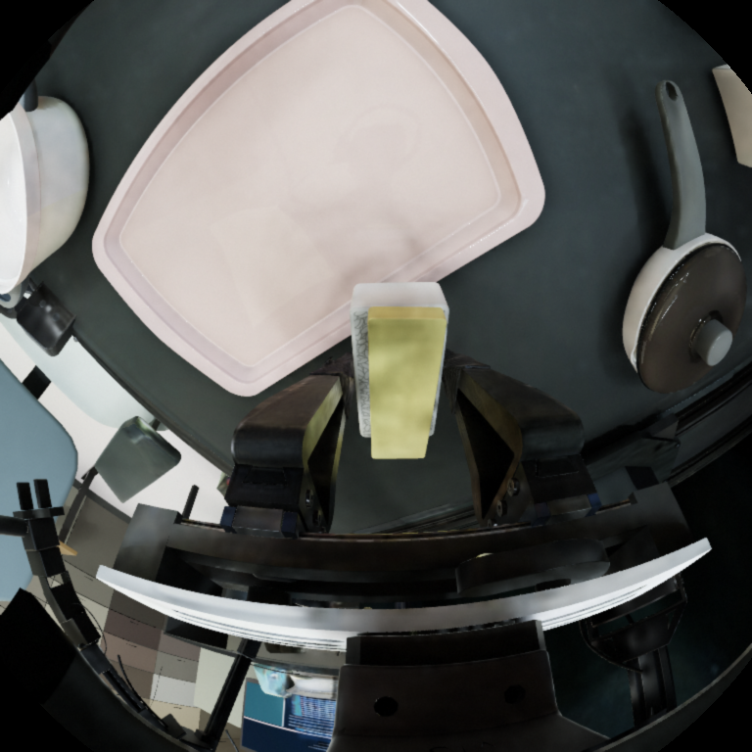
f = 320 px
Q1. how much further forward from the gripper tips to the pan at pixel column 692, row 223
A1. In the gripper's forward direction, the gap from the tips to the pan at pixel column 692, row 223 measures 6 mm.

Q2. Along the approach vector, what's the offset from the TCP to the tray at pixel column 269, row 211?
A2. The approach-axis offset between the TCP and the tray at pixel column 269, row 211 is 32 mm.

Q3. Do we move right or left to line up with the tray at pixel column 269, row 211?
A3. Compared with the jaws, the tray at pixel column 269, row 211 is off to the left.

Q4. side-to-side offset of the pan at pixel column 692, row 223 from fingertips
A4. The left/right displacement of the pan at pixel column 692, row 223 relative to the tool tip is 157 mm right.

